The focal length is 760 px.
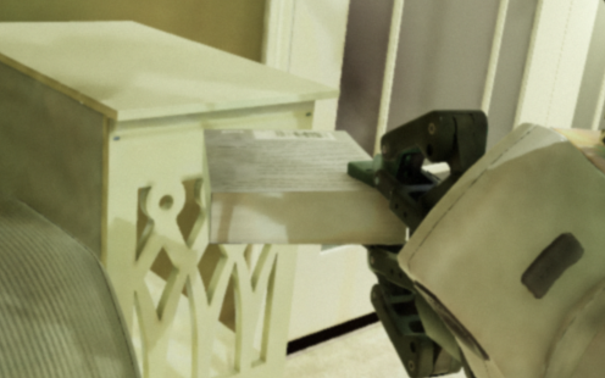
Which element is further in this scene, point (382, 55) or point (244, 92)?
point (382, 55)

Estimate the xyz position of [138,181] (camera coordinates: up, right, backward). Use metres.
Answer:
(0.007, -0.145, -0.668)

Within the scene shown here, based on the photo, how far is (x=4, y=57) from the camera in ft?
2.53

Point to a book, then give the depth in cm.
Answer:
(283, 179), 42.0 cm

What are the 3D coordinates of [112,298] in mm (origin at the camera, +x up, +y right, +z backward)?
(-82, -142, -566)

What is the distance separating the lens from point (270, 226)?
39.8 cm

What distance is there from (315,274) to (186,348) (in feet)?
2.39

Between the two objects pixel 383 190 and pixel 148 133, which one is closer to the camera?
pixel 383 190

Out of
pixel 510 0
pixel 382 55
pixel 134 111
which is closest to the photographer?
pixel 134 111

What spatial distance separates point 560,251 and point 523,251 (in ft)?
0.04

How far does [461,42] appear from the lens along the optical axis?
1.71 meters

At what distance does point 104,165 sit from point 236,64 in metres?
0.26

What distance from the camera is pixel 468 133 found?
344mm

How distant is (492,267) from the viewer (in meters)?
0.23

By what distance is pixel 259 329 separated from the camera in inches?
61.39

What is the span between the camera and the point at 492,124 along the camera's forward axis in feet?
6.20

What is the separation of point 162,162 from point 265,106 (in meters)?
0.12

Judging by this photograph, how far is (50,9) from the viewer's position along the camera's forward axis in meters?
1.08
